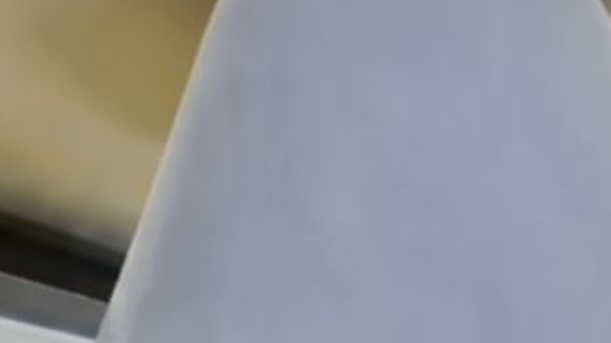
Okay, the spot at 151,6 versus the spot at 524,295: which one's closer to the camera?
spot at 524,295
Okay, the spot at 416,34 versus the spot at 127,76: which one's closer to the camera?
spot at 416,34
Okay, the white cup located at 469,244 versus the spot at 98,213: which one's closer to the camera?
white cup located at 469,244
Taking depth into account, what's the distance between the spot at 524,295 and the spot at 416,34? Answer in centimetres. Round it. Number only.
3
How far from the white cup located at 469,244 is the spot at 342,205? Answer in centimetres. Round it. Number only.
1
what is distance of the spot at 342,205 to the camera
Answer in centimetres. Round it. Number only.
7
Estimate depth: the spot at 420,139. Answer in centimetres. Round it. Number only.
7
